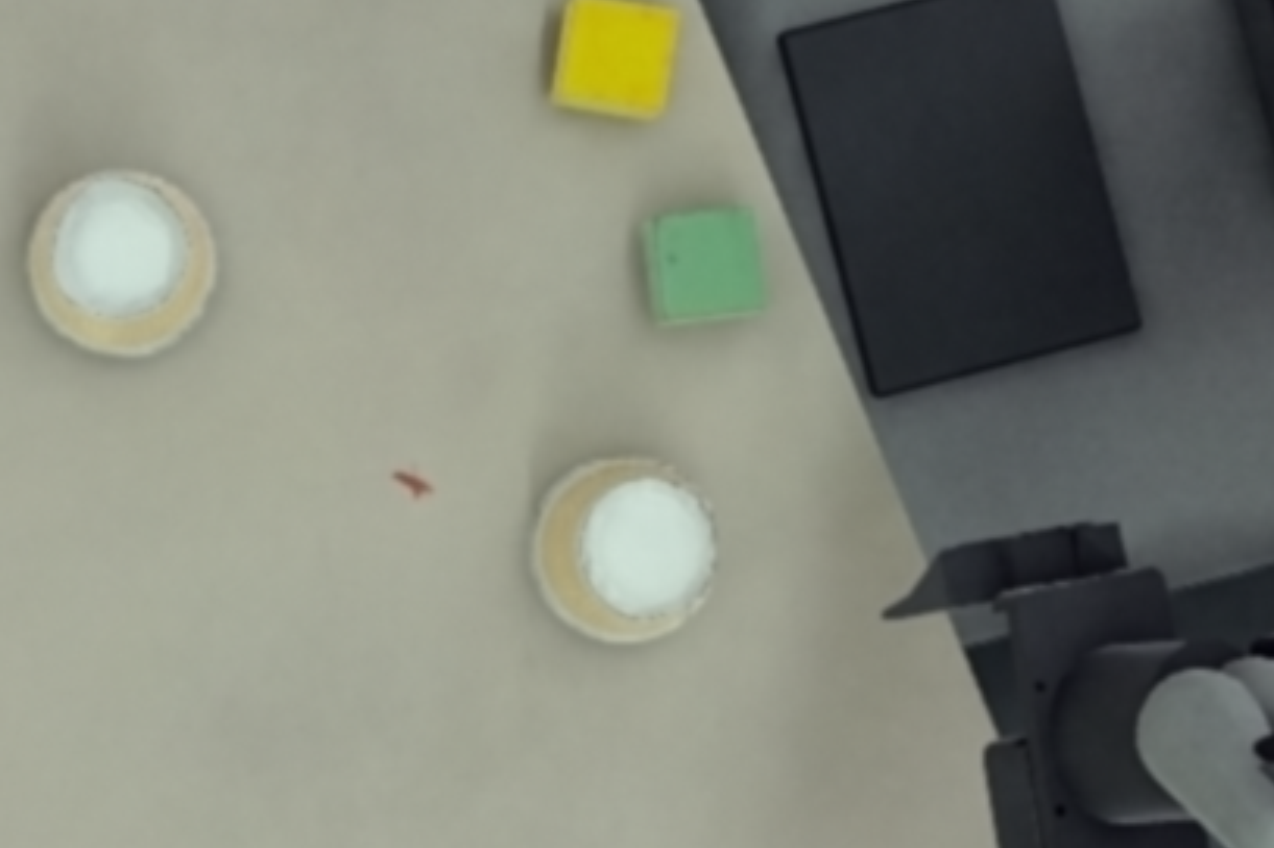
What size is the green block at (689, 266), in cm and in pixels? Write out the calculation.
Actual span ≈ 4.2 cm
Endpoints: (648, 272), (760, 258)
Span in pixels = √((760 − 648)² + (272 − 258)²) = 113 px
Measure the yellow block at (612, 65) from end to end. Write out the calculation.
Actual span ≈ 4.2 cm
Endpoints: (605, 112), (623, 3)
Span in pixels = √((623 − 605)² + (112 − 3)²) = 110 px
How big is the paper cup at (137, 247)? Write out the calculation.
Actual span ≈ 7.0 cm
Endpoints: (56, 329), (189, 197)
Span in pixels = √((189 − 56)² + (329 − 197)²) = 187 px
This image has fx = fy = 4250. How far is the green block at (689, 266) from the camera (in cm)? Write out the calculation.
Distance from the camera = focal length × actual span / span in pixels = 4250 × 4.2 / 113 = 158.0 cm
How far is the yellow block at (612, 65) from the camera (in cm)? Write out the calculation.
Distance from the camera = focal length × actual span / span in pixels = 4250 × 4.2 / 110 = 162.3 cm
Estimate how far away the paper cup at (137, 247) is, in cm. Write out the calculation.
Distance from the camera = focal length × actual span / span in pixels = 4250 × 7.0 / 187 = 159.1 cm
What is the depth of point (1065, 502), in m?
2.231
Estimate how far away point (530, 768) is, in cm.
160.8
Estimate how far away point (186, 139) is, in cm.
161.1
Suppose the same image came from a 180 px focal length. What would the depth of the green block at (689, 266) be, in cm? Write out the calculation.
Distance from the camera = focal length × actual span / span in pixels = 180 × 4.2 / 113 = 6.7 cm
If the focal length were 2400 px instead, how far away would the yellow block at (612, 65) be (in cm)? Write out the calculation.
Distance from the camera = focal length × actual span / span in pixels = 2400 × 4.2 / 110 = 91.6 cm
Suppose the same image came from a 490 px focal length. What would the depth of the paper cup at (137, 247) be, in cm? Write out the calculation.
Distance from the camera = focal length × actual span / span in pixels = 490 × 7.0 / 187 = 18.3 cm
